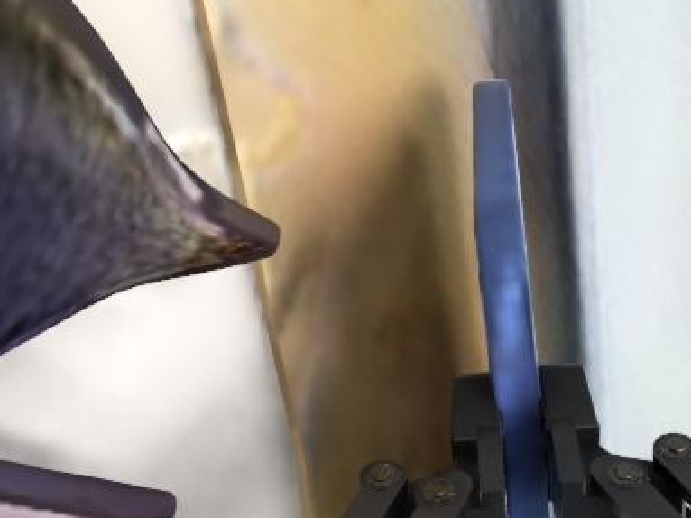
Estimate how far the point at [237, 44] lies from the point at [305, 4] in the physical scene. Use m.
about 0.02 m
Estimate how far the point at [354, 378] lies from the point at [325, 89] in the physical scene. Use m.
about 0.07 m
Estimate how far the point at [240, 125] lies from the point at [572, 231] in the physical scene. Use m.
about 0.11 m
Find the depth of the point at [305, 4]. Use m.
about 0.19 m
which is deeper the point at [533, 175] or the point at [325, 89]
the point at [533, 175]
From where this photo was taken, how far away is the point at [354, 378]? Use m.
about 0.22 m
